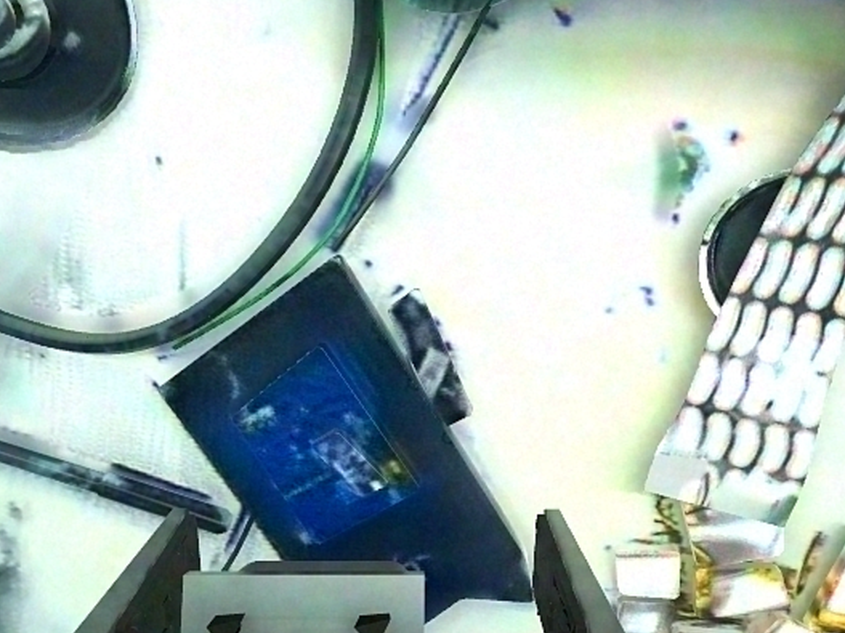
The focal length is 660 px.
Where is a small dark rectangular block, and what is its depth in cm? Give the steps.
Position in the image: (411, 311)
Endpoints: (402, 297), (457, 421)
Size in pixels = √((457 - 402)² + (421 - 297)²) = 136 px
Real size ≈ 5.0 cm
Depth = focal length × real size / size in pixels = 660 × 5.0 / 136 = 24.3 cm
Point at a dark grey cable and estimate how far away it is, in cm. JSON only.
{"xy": [305, 197], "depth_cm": 22.6}
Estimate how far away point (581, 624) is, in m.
0.130
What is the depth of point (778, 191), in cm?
21.3
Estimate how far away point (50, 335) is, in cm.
24.9
